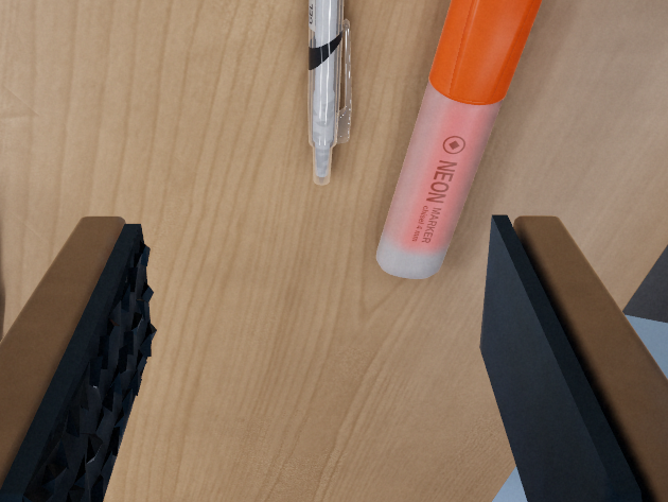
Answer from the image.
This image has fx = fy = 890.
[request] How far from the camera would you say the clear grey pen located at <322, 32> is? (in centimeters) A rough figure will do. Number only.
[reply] 26
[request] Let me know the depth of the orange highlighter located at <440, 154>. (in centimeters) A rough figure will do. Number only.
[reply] 28
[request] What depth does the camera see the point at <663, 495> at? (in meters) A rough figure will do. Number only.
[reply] 0.07
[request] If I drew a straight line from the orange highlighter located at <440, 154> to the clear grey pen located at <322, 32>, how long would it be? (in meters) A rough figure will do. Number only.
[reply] 0.06
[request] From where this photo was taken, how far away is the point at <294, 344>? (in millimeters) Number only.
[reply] 360
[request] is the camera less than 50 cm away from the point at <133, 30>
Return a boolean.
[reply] True
